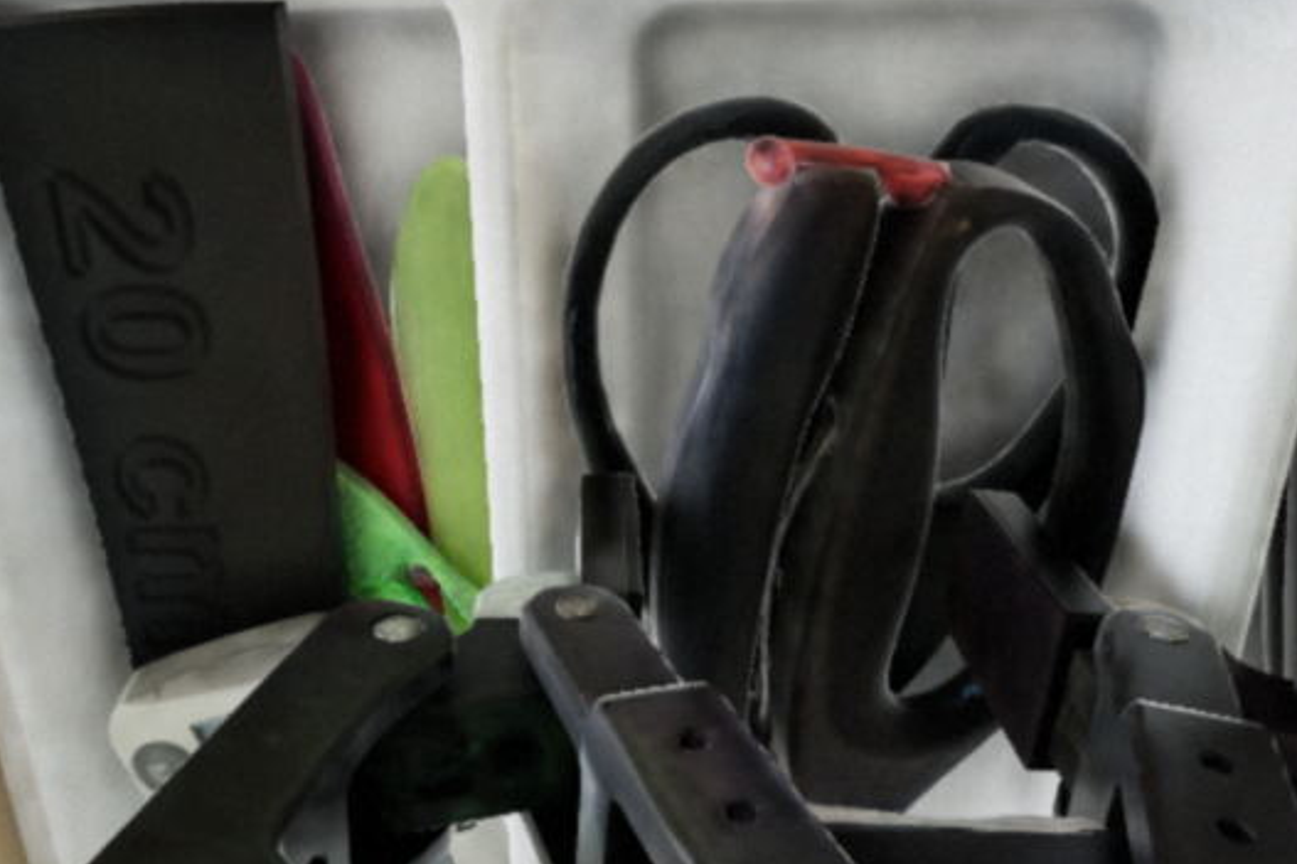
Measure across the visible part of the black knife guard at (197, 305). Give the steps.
Real span ≈ 4.8 cm
Edges: (46, 347), (319, 273)
Span in the image = √((319 − 46)² + (347 − 273)²) = 283 px
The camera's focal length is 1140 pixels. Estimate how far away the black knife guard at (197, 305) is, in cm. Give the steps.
Depth = focal length × real span ÷ span in the image = 1140 × 4.8 ÷ 283 = 19.3 cm
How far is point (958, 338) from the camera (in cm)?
18.1
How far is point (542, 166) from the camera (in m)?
0.146
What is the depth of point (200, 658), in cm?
20.9
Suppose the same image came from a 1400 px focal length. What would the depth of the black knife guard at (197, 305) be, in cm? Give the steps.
Depth = focal length × real span ÷ span in the image = 1400 × 4.8 ÷ 283 = 23.7 cm
